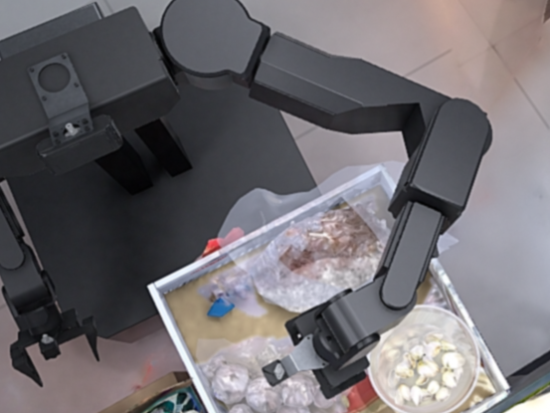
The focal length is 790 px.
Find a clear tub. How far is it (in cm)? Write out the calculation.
Pixel: (454, 356)
Opposite edges: (383, 401), (469, 328)
Apparent span = √((469 - 383)² + (401 - 328)²) = 113 px
Physical span ≈ 16.6 cm
Distance = focal length · physical span / apparent span = 790 · 16.6 / 113 = 116.1 cm
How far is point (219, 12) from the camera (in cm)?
103.5
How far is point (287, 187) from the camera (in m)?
1.760
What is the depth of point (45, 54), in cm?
100.6
